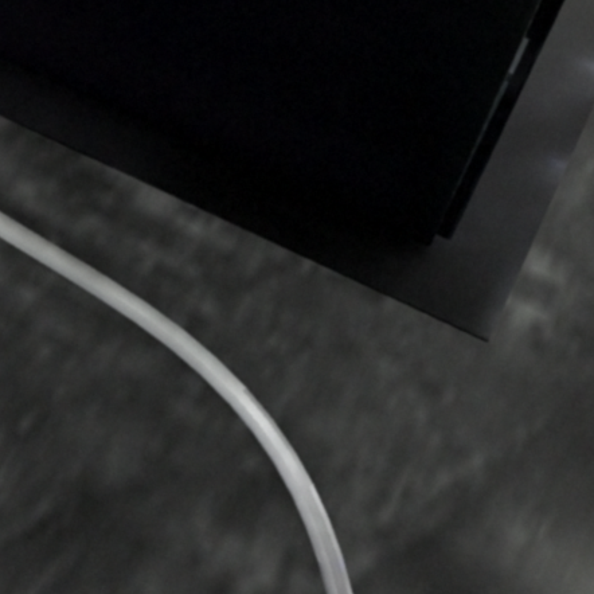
### I'd like the distance from the camera to the surface at (401, 131). (in cm) Format: JSON
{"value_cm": 10.9}

### Say whether the surface at (303, 83) is located less than 7cm from the camera that shot this. Format: JSON
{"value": false}

### How far off is the surface at (339, 55) from whoever took this picture (cm)? Format: JSON
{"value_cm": 10.2}

### Estimate depth: the surface at (15, 164). (in cm) Format: JSON
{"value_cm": 14.4}

### Checking: how far is the surface at (262, 477) from my camera right now (cm)? Format: JSON
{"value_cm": 12.3}

### How far does the surface at (262, 477) sit from the surface at (187, 507) (cm)? Format: JSON
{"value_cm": 1.6}

### How much distance separates the camera from the surface at (316, 175) (cm)? Format: JSON
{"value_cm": 13.0}

